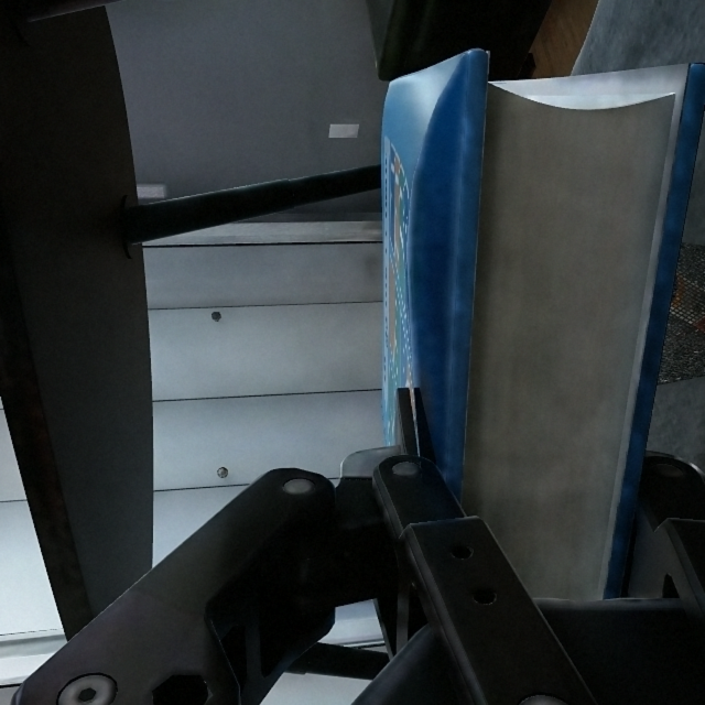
**Question:** Which is nearer in depth, pixel x=516, y=206 or the grey mesh bin at x=682, y=376?
**Answer:** Pixel x=516, y=206.

**Question:** Please tell me the depth of pixel x=73, y=216 as seen from the camera. (in cm)
**Answer:** 50.9 cm.

**Question:** How much distance separates the camera from pixel x=240, y=566, in cm?
**Answer:** 9.7 cm.

**Question:** Where along the depth axis is pixel x=683, y=87, counting from the camera, in cm?
**Answer:** 9.7 cm.

**Question:** How far away does pixel x=442, y=573 sit from the point where this was shot, in cm?
**Answer:** 8.8 cm.

**Question:** How far would I have to move to get from the grey mesh bin at x=682, y=376 to pixel x=326, y=527 in a straight line, in cm?
**Answer:** 49.9 cm.

